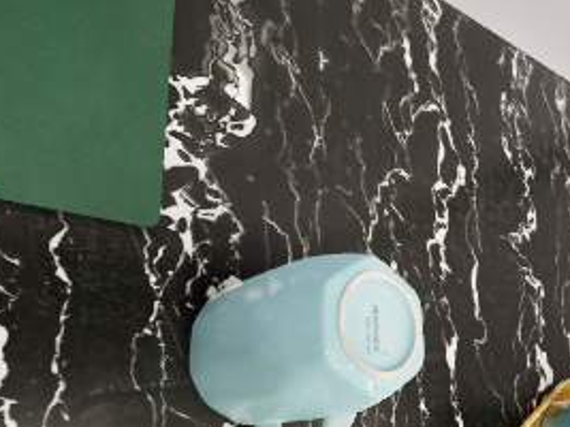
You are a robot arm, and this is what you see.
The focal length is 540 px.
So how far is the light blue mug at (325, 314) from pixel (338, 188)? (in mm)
185 mm.
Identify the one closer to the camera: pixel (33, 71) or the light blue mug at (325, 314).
The light blue mug at (325, 314).
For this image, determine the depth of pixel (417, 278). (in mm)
405 mm.
